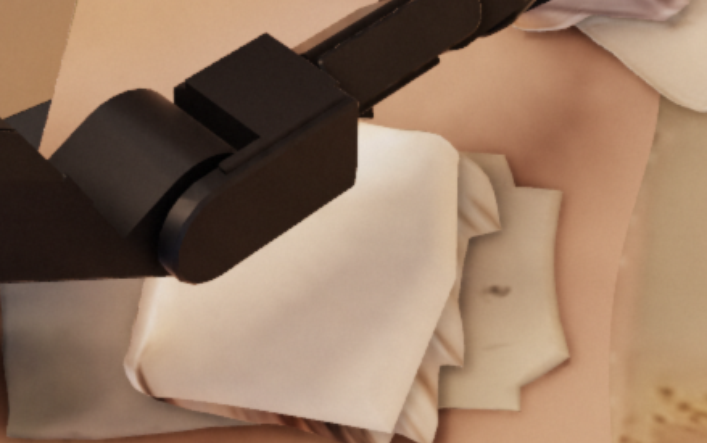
- the spot at pixel (422, 434) distance to camera: 4.4 ft
- the spot at pixel (116, 113) or the spot at pixel (511, 163) farther away: the spot at pixel (511, 163)
- camera range to the spot at pixel (334, 211): 4.5 ft
- range to the spot at pixel (343, 392): 4.3 ft
- the spot at pixel (691, 13) depth value: 4.9 ft
- depth to the spot at pixel (656, 107): 4.8 ft
- range the spot at pixel (116, 113) to the spot at pixel (656, 107): 1.9 ft
